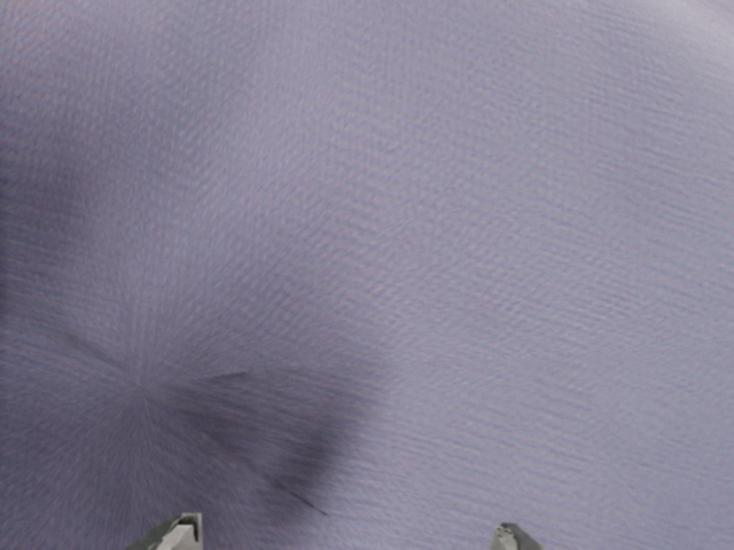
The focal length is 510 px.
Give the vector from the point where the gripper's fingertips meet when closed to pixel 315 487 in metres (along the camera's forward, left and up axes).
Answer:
(0.050, 0.010, -0.010)

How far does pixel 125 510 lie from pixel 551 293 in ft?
0.426

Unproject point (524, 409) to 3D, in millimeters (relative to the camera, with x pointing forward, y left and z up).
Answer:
(146, -45, -38)

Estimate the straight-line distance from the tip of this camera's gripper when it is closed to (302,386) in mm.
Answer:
58

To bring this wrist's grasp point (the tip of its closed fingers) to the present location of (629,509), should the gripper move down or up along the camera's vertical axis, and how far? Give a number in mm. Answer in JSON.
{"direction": "down", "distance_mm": 19}

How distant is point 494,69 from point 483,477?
12.2 centimetres

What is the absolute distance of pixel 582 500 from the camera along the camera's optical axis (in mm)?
146

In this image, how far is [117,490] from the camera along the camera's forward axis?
0.135 m

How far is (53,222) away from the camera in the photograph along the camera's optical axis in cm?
15.2

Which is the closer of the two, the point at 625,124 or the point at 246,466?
the point at 246,466

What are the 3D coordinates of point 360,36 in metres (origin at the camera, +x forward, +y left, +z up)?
(0.160, 0.002, 0.075)

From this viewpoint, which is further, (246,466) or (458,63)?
(458,63)

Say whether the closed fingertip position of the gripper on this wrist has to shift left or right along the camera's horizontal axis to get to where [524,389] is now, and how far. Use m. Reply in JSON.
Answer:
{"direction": "right", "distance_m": 0.049}

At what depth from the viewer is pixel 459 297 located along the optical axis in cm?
14.6

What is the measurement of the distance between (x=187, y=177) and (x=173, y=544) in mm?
108

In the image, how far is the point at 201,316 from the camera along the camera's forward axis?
0.146 metres

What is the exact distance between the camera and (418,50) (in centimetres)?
15.9

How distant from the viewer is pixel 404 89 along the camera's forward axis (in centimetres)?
15.7

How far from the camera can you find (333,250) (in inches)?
5.83

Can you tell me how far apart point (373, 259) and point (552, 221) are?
5.4 centimetres

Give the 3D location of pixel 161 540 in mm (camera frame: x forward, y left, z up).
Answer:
(78, 32, -41)

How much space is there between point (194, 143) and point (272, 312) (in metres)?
0.058

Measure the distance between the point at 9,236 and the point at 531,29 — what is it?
0.560ft

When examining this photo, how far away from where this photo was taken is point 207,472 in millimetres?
134
